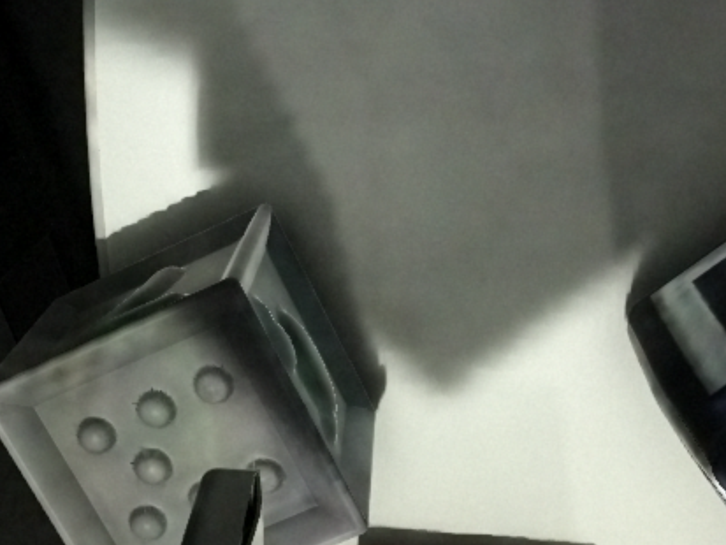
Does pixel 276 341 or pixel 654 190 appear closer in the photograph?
pixel 276 341

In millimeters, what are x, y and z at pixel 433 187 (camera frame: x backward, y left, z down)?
(-267, -15, -18)

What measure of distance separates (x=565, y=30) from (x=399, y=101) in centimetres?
3.6

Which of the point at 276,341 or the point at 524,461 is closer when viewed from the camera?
the point at 276,341

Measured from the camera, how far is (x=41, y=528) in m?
1.130

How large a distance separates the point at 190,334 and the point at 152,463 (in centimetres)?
2.6

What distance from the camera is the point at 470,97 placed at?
0.261m

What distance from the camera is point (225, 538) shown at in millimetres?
133

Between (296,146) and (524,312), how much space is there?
0.061m

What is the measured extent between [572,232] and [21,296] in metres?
0.740

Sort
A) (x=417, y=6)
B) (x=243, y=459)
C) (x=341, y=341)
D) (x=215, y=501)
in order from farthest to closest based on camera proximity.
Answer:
1. (x=341, y=341)
2. (x=417, y=6)
3. (x=243, y=459)
4. (x=215, y=501)

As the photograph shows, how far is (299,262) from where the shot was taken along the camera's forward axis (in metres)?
0.271

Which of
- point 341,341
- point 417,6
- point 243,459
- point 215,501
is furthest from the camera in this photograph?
point 341,341

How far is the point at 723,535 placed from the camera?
0.947 feet

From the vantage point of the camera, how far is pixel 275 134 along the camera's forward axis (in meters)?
0.265

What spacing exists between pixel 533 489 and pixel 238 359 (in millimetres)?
93

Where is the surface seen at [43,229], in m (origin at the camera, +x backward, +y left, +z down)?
(-0.903, 0.229, -0.031)

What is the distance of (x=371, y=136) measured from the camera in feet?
0.866

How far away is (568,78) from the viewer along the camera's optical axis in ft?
0.849

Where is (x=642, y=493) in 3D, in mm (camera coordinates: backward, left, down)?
(-286, -64, 50)

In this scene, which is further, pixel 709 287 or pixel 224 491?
pixel 709 287

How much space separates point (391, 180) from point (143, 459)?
0.080 meters

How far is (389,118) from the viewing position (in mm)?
263
